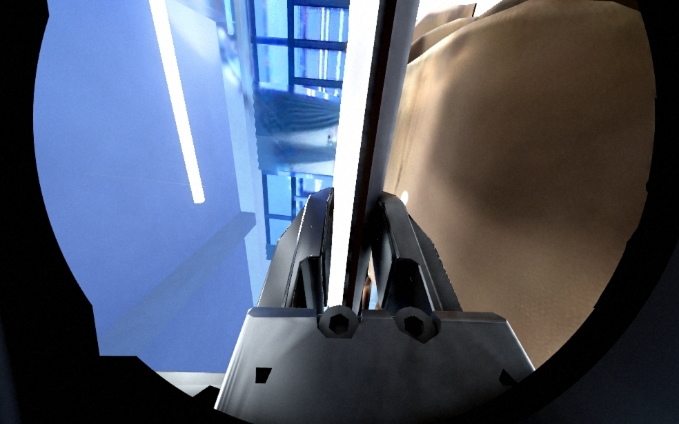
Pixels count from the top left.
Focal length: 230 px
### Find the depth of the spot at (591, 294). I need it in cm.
About 14.6 cm from the camera.

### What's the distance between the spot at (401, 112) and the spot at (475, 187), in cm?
Around 18.2 cm.

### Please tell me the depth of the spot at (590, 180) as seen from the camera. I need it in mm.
Looks like 142 mm.

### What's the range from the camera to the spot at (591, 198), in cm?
The camera is 14.2 cm from the spot at (591, 198).

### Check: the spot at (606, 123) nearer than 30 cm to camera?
yes

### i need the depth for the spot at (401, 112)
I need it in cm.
Roughly 34.2 cm from the viewpoint.

